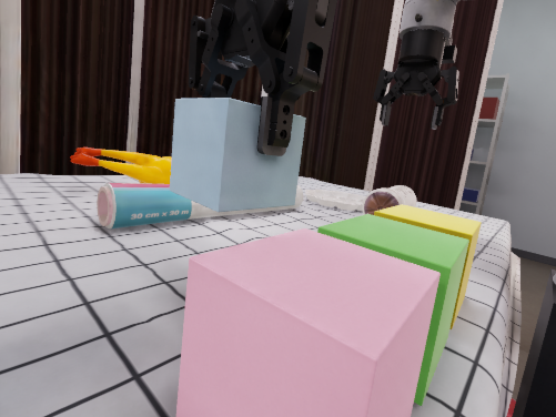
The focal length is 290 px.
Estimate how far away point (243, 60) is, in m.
0.219
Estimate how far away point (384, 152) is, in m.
1.342
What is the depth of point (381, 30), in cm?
124.5
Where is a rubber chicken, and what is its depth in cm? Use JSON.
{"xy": [158, 165], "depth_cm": 49.6}
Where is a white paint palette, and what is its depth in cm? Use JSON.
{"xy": [327, 197], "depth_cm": 67.7}
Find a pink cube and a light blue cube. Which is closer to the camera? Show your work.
Pink cube: pixel (297, 334), depth ≈ 7.5 cm
Light blue cube: pixel (249, 179), depth ≈ 19.6 cm
Comparison: 7.5 < 19.6
Answer: pink cube
